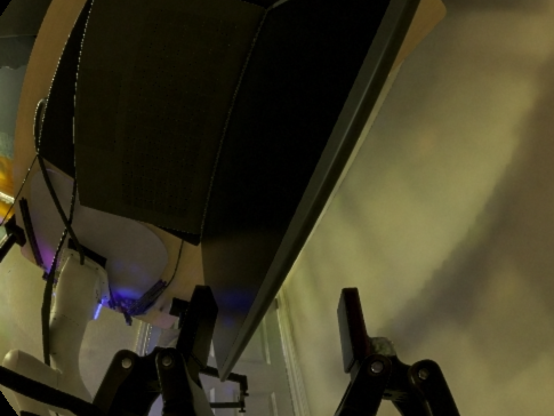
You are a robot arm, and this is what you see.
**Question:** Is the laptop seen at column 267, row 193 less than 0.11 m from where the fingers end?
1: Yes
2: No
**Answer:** 1: Yes

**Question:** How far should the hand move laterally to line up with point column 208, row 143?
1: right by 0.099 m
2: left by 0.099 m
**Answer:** 2: left by 0.099 m

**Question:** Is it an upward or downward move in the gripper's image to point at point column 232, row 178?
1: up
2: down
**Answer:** 1: up

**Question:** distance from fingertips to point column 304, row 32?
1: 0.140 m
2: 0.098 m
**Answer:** 1: 0.140 m

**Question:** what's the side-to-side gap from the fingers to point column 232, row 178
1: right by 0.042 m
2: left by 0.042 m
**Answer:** 2: left by 0.042 m

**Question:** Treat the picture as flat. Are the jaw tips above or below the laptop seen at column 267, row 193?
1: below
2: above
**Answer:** 1: below

